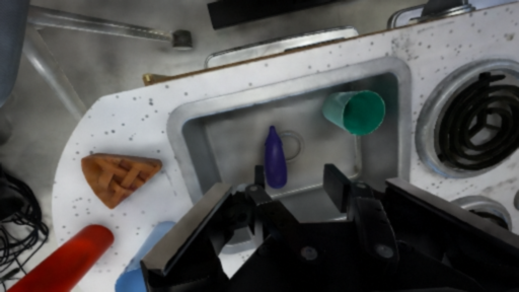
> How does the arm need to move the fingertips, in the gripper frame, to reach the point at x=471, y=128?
right by 0.208 m, up by 0.022 m and forward by 0.063 m
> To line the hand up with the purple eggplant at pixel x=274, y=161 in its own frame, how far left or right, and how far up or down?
left by 0.007 m and down by 0.029 m
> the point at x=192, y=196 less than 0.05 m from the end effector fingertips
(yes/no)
no
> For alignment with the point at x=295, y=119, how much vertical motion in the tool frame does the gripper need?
up by 0.021 m
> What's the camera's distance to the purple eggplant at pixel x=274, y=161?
0.268 m
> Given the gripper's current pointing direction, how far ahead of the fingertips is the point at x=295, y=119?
0.124 m
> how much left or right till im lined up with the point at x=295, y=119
right by 0.024 m
